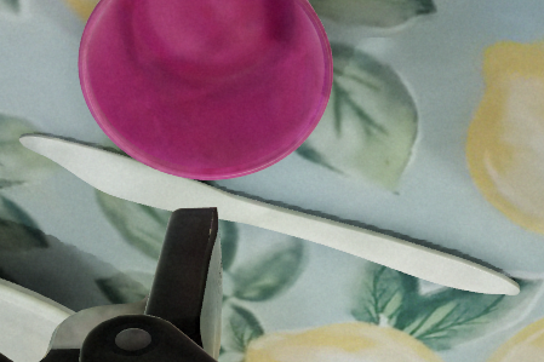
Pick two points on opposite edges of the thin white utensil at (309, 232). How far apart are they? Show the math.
Real span ≈ 15.7 cm
Endpoints: (28, 148), (515, 295)
Apparent span = √((515 - 28)² + (295 - 148)²) = 509 px
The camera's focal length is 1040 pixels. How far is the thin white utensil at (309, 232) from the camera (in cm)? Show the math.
Distance from the camera = focal length · real span / apparent span = 1040 · 15.7 / 509 = 32.1 cm
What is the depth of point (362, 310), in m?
0.341
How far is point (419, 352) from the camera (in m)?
0.356
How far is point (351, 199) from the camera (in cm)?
31.1
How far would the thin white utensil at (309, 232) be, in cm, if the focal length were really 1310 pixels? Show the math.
Distance from the camera = focal length · real span / apparent span = 1310 · 15.7 / 509 = 40.4 cm
